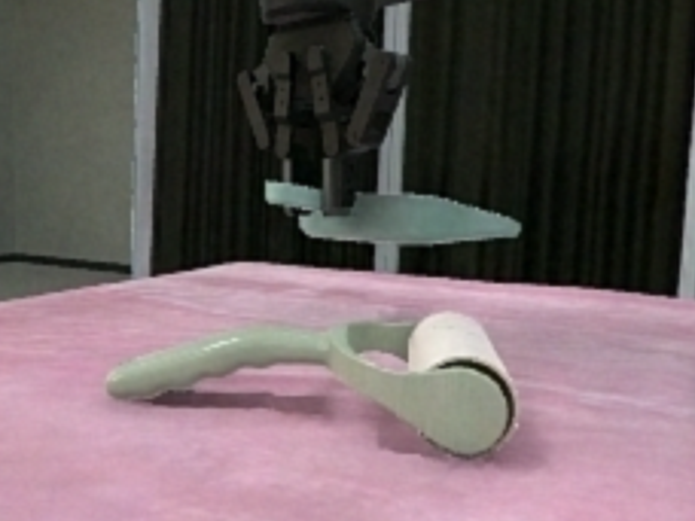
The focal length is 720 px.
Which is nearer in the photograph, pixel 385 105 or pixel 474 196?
pixel 385 105

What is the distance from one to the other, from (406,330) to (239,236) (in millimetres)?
710

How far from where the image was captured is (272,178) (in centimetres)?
113.1

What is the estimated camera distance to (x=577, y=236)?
1109mm

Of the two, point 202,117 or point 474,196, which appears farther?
point 474,196

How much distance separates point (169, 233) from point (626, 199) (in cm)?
63.7

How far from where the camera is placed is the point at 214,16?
3.301 ft

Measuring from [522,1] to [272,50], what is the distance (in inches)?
30.67

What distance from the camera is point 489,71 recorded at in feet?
3.912

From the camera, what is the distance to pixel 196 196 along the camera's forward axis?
1016 mm

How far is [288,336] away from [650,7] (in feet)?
2.873

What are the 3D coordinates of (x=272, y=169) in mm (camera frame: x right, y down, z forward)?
(-123, -144, 1128)

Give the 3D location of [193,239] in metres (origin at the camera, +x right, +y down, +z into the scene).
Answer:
(-0.225, -0.031, 1.020)

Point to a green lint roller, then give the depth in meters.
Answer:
(455, 379), 0.304 meters

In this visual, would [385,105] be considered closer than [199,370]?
No

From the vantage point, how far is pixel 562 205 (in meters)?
1.124

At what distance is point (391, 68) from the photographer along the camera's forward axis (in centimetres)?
42.9

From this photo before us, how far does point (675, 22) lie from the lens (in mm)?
997
